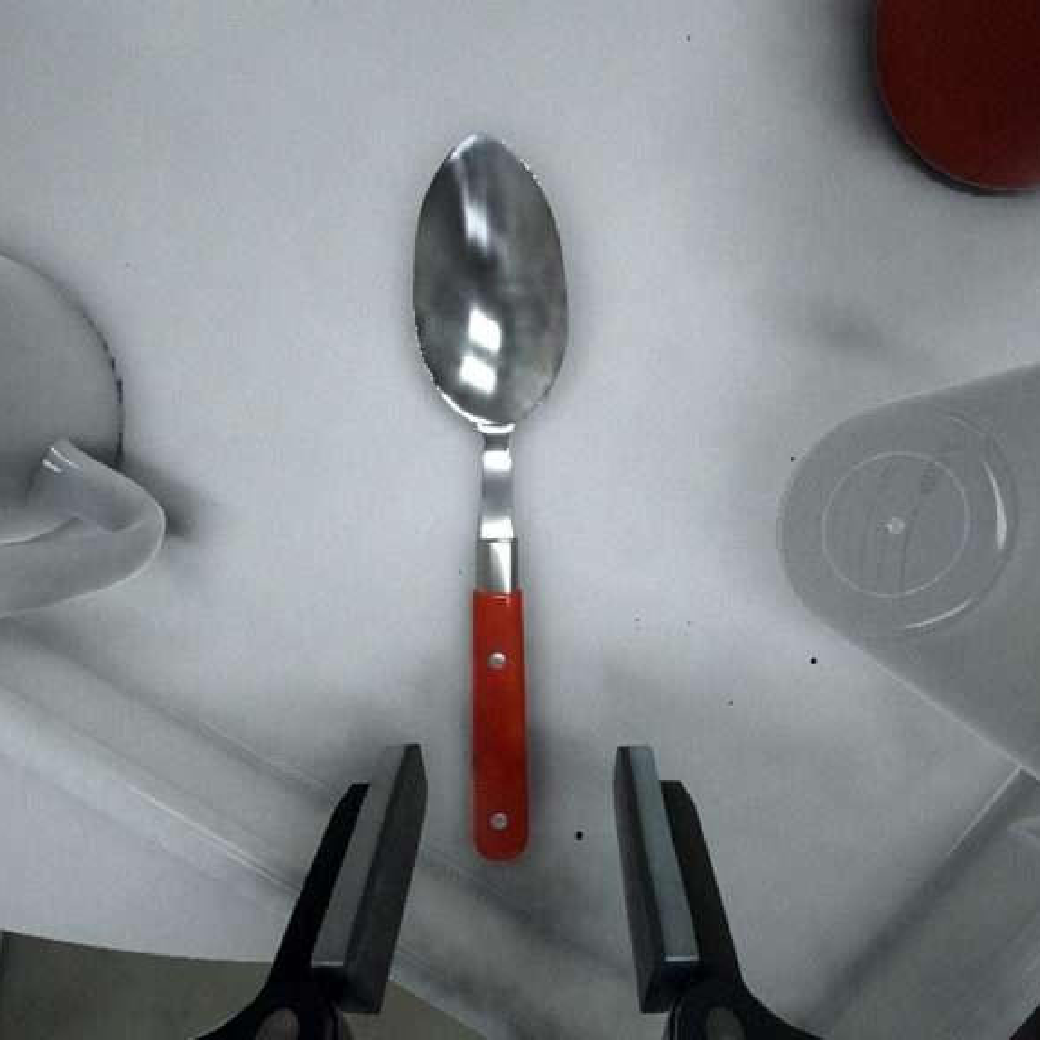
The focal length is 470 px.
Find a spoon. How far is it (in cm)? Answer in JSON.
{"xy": [510, 340], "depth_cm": 12.8}
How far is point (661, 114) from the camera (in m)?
0.123
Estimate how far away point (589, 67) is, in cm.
12.2
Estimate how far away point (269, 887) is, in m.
0.123
